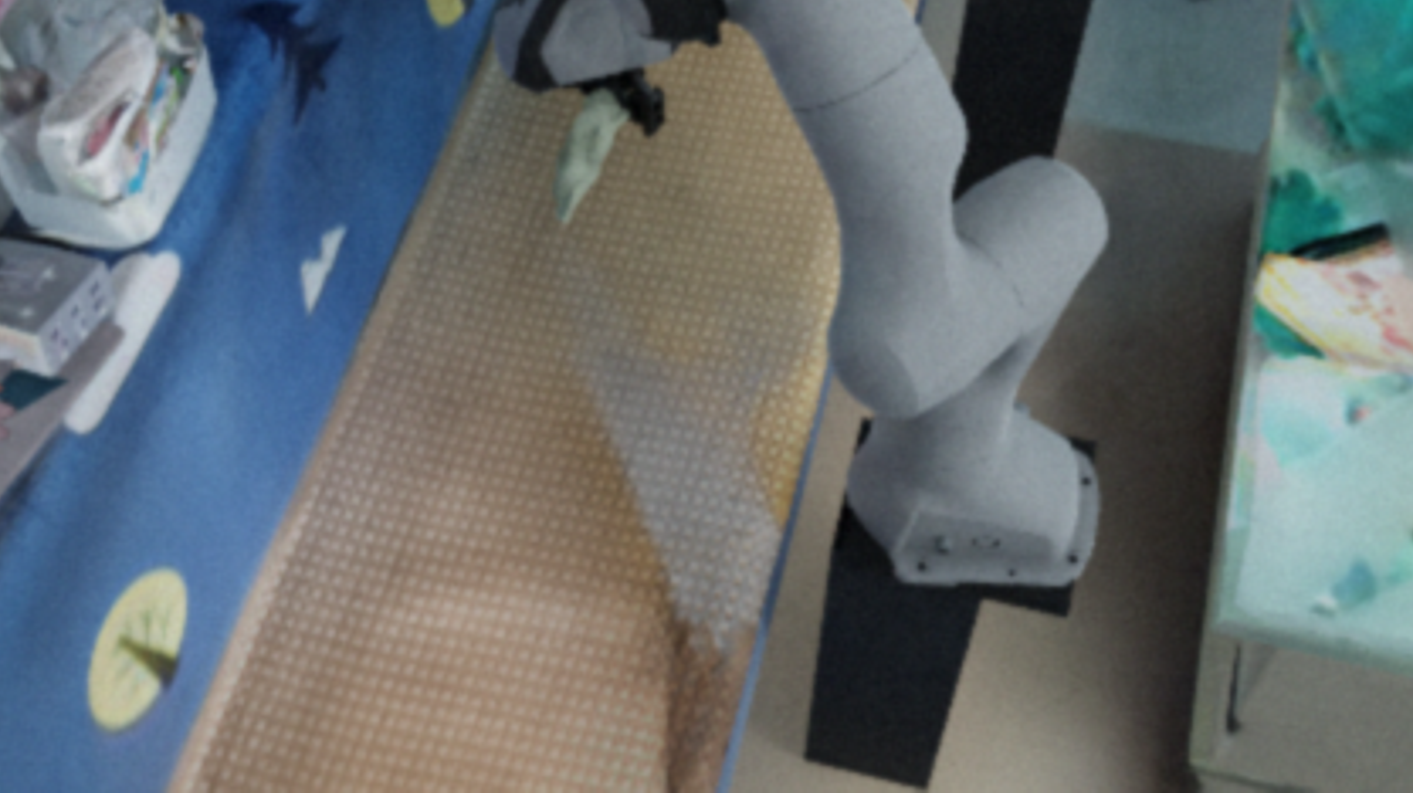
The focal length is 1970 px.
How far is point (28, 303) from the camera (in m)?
1.544
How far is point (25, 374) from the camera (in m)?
1.552
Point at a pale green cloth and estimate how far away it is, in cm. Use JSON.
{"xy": [581, 174], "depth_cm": 208.2}
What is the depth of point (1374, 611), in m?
1.792
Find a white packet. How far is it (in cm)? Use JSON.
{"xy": [72, 154], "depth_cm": 149.2}
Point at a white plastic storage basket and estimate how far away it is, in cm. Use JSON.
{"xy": [198, 89], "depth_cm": 169.1}
